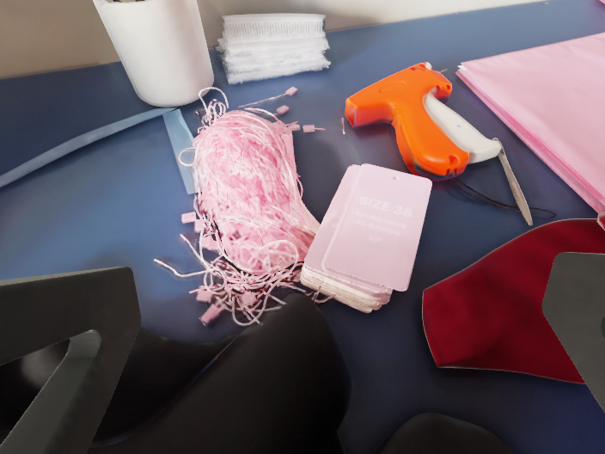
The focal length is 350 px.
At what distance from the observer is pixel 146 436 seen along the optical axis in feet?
0.480

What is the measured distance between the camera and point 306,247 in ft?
0.724

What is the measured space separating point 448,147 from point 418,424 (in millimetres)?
190

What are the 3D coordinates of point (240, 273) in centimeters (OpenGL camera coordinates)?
(-4.0, -3.0, -22.7)

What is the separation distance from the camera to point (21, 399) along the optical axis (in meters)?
0.163

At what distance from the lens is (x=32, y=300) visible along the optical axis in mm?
48

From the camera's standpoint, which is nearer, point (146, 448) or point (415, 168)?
point (146, 448)

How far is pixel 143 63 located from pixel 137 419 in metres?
0.267

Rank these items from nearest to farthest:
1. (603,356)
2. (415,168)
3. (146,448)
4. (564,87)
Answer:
1. (603,356)
2. (146,448)
3. (415,168)
4. (564,87)

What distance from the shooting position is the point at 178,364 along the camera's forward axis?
0.610 ft

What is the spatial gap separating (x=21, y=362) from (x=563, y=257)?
0.729 ft

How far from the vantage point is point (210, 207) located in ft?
0.797

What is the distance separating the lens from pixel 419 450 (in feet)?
0.510

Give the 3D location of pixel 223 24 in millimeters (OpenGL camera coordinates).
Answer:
(-81, 209, -366)

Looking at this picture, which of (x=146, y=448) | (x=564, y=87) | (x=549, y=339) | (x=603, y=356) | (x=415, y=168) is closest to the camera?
(x=603, y=356)

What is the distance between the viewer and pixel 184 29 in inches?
11.36

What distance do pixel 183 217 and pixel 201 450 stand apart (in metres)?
0.155

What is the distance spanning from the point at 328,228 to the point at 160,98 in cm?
21.8

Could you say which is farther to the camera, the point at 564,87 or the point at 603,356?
the point at 564,87

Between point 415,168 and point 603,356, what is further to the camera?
point 415,168

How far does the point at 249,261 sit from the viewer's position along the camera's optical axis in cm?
22.2

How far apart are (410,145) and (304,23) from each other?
0.641 feet

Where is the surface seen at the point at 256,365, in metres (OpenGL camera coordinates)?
(-0.022, -0.065, -0.165)
